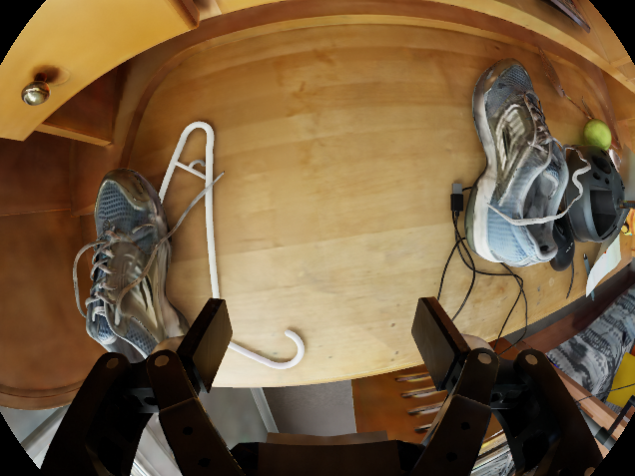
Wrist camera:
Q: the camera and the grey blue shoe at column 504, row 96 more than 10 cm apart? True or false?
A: True.
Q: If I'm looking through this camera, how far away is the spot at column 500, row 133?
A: 19.7 cm.
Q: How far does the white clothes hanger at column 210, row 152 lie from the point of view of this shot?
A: 24.6 cm.
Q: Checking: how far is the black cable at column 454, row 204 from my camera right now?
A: 25.2 cm.
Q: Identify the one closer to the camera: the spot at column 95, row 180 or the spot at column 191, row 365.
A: The spot at column 191, row 365.
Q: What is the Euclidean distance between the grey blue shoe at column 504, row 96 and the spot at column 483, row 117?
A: 3.9 cm.
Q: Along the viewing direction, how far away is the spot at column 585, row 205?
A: 20.9 cm.
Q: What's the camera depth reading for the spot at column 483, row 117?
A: 22.2 cm.
